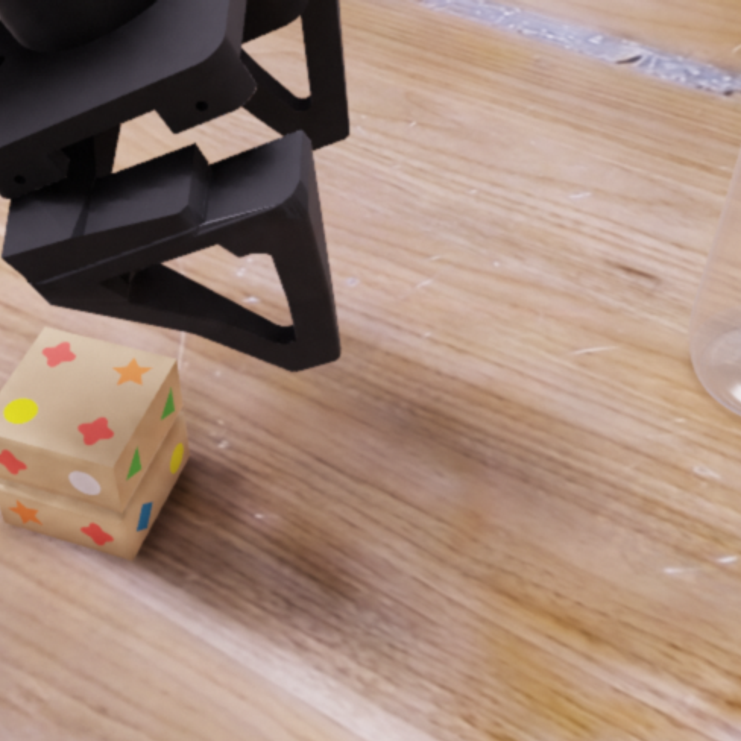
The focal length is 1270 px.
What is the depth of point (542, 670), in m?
0.375
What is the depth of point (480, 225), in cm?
50.9
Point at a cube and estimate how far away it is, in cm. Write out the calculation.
Position in the image: (56, 465)
Edges: (53, 537), (111, 343)
Apparent span = sqrt((111 - 53)**2 + (537 - 343)**2) = 202 px
Real span ~ 6.6 cm
Depth = focal length * real span / apparent span = 1270 * 6.6 / 202 = 41.5 cm
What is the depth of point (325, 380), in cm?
45.8
